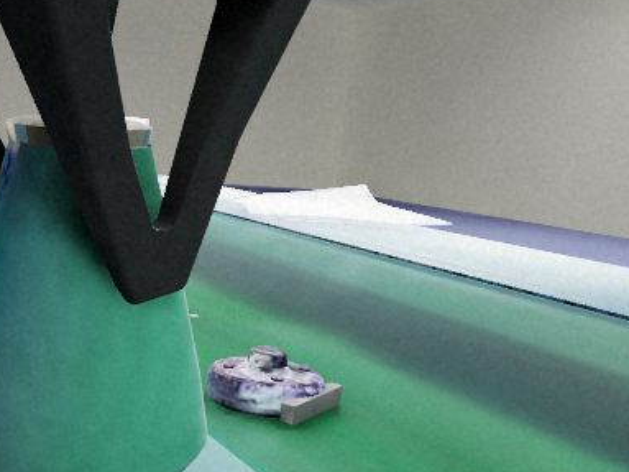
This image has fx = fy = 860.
The white sheets at pixel <329, 201> — depth?
=> about 163.3 cm
Estimate how far the point at <243, 51> lies from the white sheets at pixel <329, 201> in the physical scene.
=> about 147.4 cm
Please identify which of the point at <40, 448> and the point at <557, 318> is nearest the camera.
=> the point at <40, 448>
